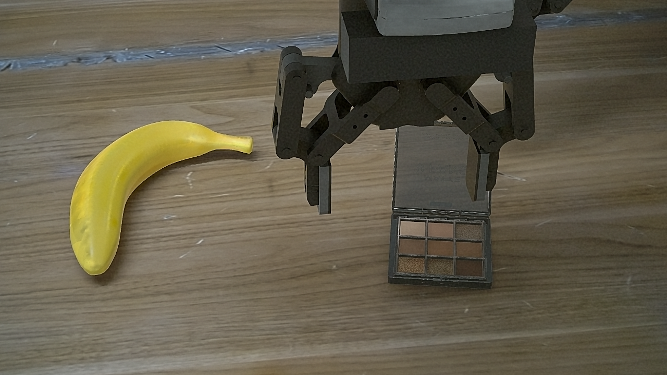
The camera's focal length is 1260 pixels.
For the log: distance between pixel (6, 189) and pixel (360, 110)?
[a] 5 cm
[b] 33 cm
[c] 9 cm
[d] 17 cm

b

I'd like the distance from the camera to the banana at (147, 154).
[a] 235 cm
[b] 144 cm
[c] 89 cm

c

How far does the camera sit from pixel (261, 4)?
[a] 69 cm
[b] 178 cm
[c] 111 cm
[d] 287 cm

c

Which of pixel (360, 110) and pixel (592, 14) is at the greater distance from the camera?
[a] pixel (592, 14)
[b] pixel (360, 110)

a

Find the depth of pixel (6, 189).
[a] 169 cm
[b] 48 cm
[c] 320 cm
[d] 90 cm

d

